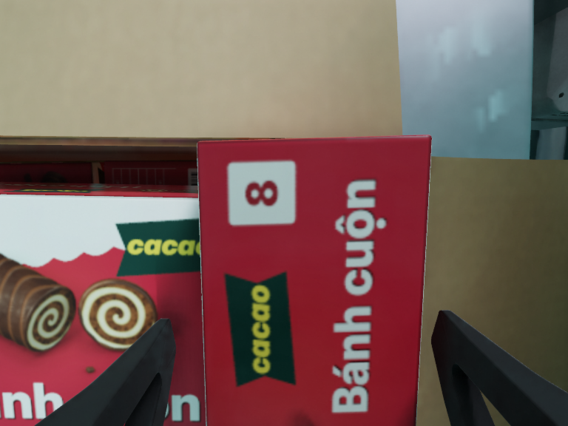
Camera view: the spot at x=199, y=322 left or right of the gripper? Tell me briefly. Pretty sure it's left.
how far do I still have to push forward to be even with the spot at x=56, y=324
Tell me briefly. 0.016 metres ahead.
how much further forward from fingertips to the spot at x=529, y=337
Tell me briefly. 0.040 metres.
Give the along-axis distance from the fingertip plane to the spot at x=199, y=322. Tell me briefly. Roughly 0.017 metres.
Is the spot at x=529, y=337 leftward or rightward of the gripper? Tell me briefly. Right!
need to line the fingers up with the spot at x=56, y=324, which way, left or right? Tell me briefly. I'd say left.
